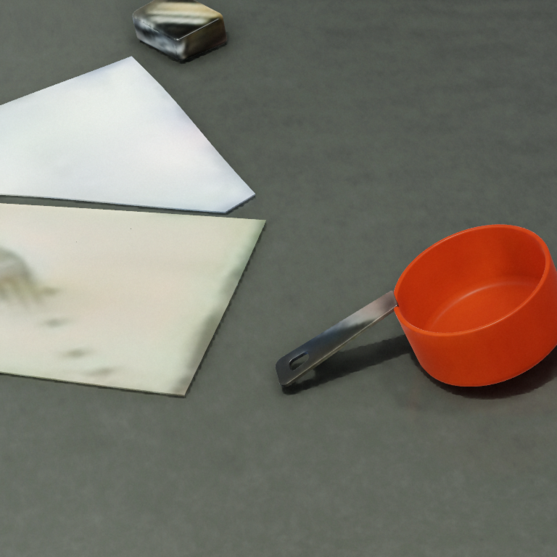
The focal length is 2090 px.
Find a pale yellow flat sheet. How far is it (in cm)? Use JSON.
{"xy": [140, 308], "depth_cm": 98.0}
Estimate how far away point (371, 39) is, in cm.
114.2
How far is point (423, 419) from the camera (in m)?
0.897
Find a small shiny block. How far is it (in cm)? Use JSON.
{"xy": [198, 35], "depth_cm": 114.3}
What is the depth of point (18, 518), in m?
0.882
